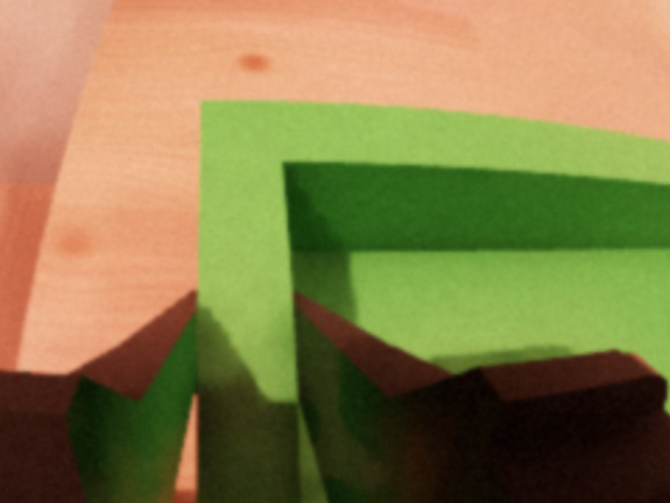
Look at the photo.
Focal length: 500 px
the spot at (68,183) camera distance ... 183 mm
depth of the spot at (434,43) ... 265 mm
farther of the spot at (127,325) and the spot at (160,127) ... the spot at (160,127)
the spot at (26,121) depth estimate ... 636 mm
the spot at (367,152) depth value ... 137 mm
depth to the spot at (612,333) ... 202 mm
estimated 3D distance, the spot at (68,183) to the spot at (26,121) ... 602 mm
